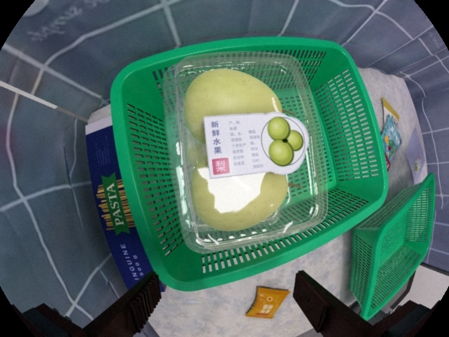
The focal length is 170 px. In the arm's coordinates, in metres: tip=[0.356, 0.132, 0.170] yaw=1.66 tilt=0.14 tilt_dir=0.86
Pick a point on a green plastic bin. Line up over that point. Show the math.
Green plastic bin: at (186, 276)
Spot straight below the gripper: (215, 225)
Offset right in the picture ≈ -0.036 m
Offset up in the picture ≈ -0.034 m
Picture right, in the arm's axes = (cos(yaw), sin(yaw)) = (cos(1.66), sin(1.66)) = (-0.089, 0.996)
Picture up, in the arm's axes = (-sin(yaw), cos(yaw)) = (-0.996, -0.089)
Move = offset right × picture right + offset up × picture up = -0.036 × (-0.089, 0.996) + (-0.034) × (-0.996, -0.089) = (0.037, -0.033) m
Target = tip + move = (0.356, 0.132) + (0.037, -0.033) = (0.393, 0.099) m
Length of the move = √(0.037² + (-0.033)²) = 0.050 m
Lined up before the move (within 0.02 m)? 0.050 ≥ 0.02, so no
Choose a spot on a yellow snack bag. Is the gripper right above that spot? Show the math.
Yellow snack bag: at (262, 309)
Spot straight below the gripper: (215, 225)
Offset right in the picture ≈ 0.083 m
Offset up in the picture ≈ -0.174 m
Picture right, in the arm's axes = (cos(yaw), sin(yaw)) = (cos(1.66), sin(1.66)) = (-0.089, 0.996)
Picture up, in the arm's axes = (-sin(yaw), cos(yaw)) = (-0.996, -0.089)
Move = offset right × picture right + offset up × picture up = 0.083 × (-0.089, 0.996) + (-0.174) × (-0.996, -0.089) = (0.166, 0.098) m
Target = tip + move = (0.356, 0.132) + (0.166, 0.098) = (0.522, 0.230) m
Length of the move = √(0.166² + 0.098²) = 0.193 m
Lined up (within 0.02 m)? 0.193 ≥ 0.02, so no
